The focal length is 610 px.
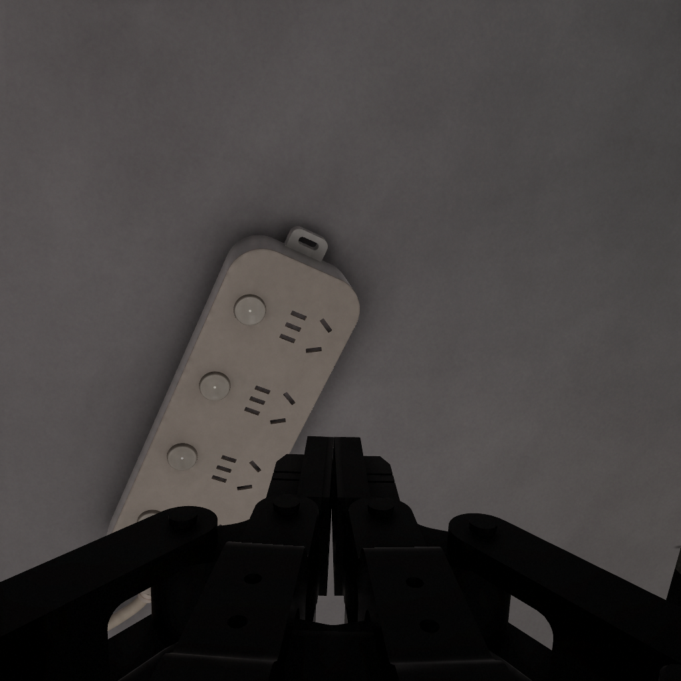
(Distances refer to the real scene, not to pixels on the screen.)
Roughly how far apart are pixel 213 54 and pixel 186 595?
24.2 centimetres

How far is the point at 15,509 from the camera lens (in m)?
0.338

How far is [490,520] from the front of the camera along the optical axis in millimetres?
109

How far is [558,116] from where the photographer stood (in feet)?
1.006

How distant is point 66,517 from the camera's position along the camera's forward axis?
34.5cm

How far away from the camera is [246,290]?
0.918 feet

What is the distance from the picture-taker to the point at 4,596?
3.38 inches

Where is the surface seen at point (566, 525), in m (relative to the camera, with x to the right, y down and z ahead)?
(0.151, 0.124, 0.405)

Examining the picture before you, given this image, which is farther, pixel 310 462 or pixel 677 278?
pixel 677 278

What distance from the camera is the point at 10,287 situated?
29.5 cm

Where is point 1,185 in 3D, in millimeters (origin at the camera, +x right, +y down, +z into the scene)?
(-155, -71, 278)

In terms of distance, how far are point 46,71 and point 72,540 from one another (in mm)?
250

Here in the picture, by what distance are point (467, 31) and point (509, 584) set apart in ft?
0.871

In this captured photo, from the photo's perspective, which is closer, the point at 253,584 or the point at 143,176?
the point at 253,584

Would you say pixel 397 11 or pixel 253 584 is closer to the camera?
pixel 253 584

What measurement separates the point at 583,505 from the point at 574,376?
0.098 m

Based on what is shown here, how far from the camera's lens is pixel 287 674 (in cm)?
7.4
